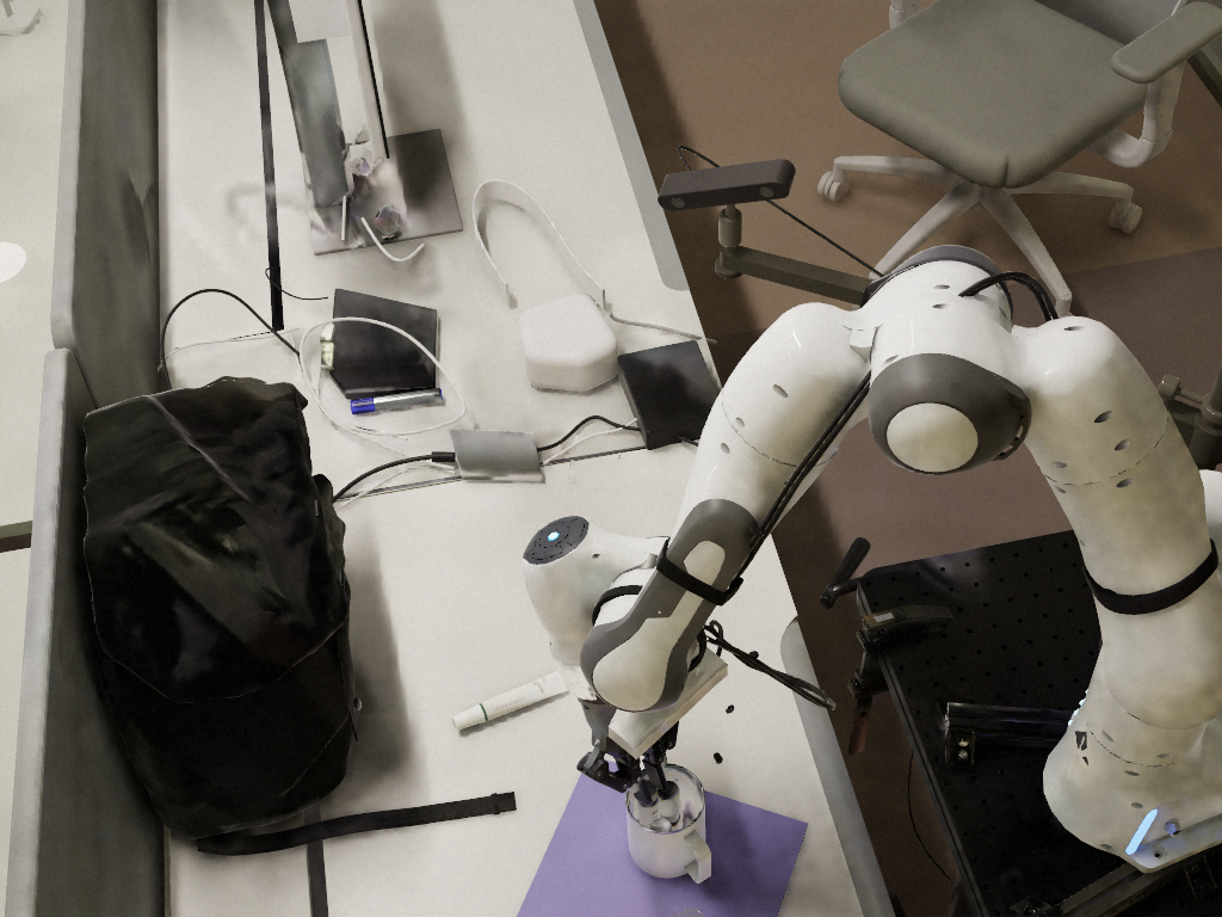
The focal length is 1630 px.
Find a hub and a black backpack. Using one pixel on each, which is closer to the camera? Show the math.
Hub: pixel (479, 462), depth ≈ 215.9 cm
Black backpack: pixel (240, 682), depth ≈ 162.7 cm
Depths: 162.7 < 215.9
Closer to the camera: black backpack
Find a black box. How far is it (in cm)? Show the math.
Location: (661, 399)
Opposite edges: (629, 404), (712, 379)
Apparent size = sqrt((712 - 629)^2 + (404 - 379)^2) = 87 px
Physical size ≈ 11.8 cm
Depth = focal length * physical size / apparent size = 1630 * 11.8 / 87 = 221.1 cm
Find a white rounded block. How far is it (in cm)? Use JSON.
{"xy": [567, 336], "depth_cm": 224.5}
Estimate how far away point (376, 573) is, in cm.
207.4
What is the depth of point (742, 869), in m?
1.77
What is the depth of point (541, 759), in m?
1.88
